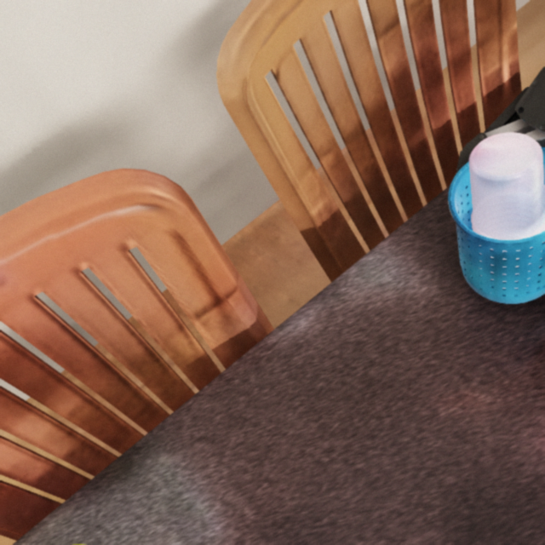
How long would a straight line from the point at (6, 224) to the chair at (272, 37) be? Measure in m. Round it. Number only.
0.31
Compute the depth difference, the point at (408, 110) minus the point at (81, 533). Measure in m. Round it. Number only.
0.19
In terms of distance from the camera, does the point at (6, 224) exceed the chair at (272, 37)? Write 1 for yes and 0 for no.
0
Need the farther of the point at (296, 240) and the point at (283, 427) from the camera.
point at (296, 240)
Depth estimate for the point at (254, 100), please. Measure in m. Round it. Number only.
0.59
